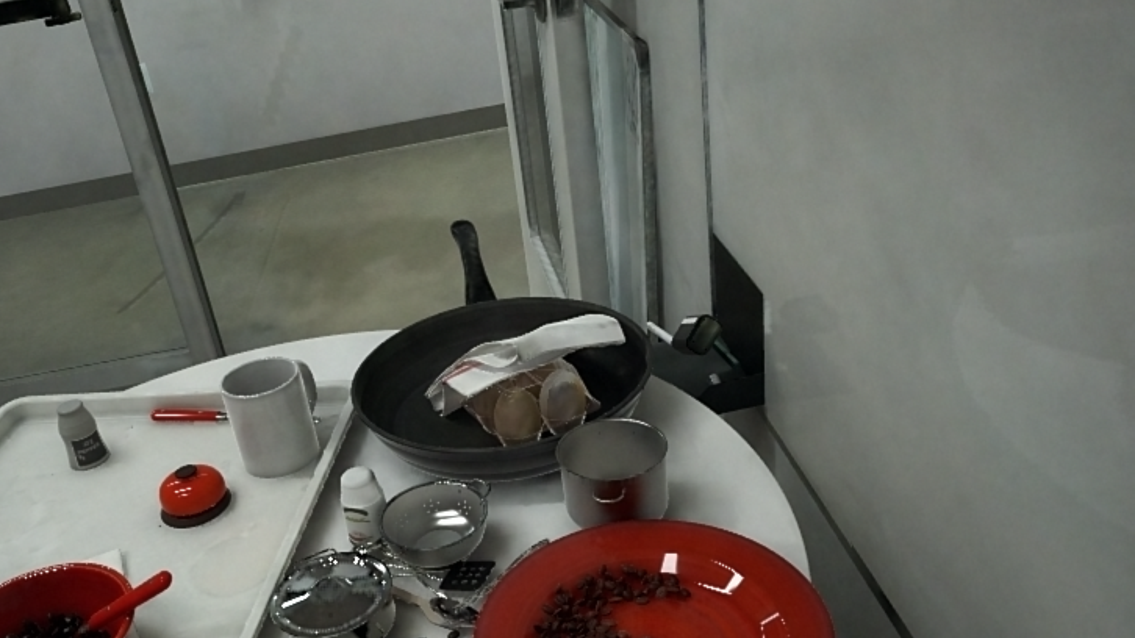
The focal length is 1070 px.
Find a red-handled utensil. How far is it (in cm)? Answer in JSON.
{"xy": [153, 588], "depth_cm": 81.4}
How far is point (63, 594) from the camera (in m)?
0.91
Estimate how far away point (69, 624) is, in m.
0.90
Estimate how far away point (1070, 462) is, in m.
0.66
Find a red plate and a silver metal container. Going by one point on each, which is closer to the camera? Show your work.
Red plate: pixel (765, 616), depth ≈ 79.8 cm
Silver metal container: pixel (629, 469), depth ≈ 97.7 cm
Compare the depths: 79.8 < 97.7
Closer to the camera: red plate
